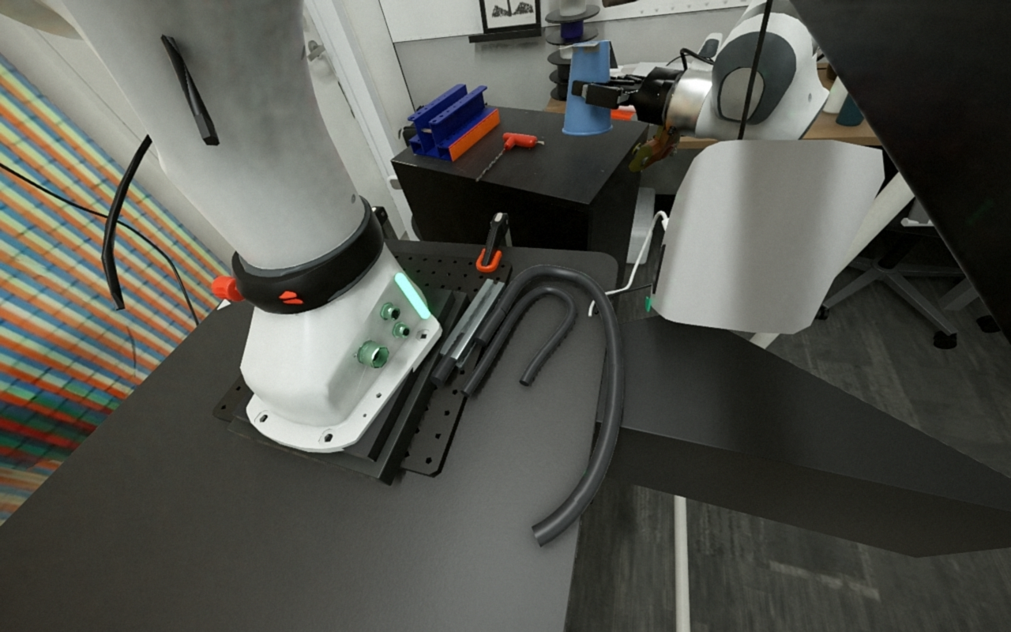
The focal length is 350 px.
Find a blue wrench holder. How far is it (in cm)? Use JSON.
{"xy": [448, 116], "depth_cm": 73.3}
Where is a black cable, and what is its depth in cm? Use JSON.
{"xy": [608, 424], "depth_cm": 34.4}
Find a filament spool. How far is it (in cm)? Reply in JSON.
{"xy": [564, 14], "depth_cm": 129.2}
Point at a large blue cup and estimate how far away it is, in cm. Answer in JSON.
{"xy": [595, 119], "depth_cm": 62.1}
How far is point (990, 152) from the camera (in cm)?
4.7
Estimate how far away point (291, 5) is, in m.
0.168
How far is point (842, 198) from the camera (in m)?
0.240
